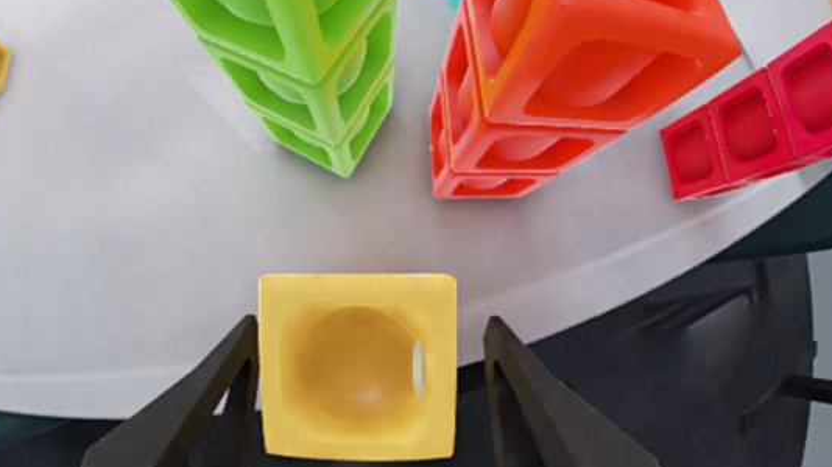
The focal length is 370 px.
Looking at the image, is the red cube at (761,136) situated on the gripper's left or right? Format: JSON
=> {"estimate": "right"}
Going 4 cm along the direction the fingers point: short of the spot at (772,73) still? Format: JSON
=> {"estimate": false}
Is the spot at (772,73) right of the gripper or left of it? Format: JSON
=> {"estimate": "right"}
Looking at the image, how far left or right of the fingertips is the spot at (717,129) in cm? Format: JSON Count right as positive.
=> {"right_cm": 17.1}
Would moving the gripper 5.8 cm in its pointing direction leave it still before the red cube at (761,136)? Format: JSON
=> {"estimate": false}
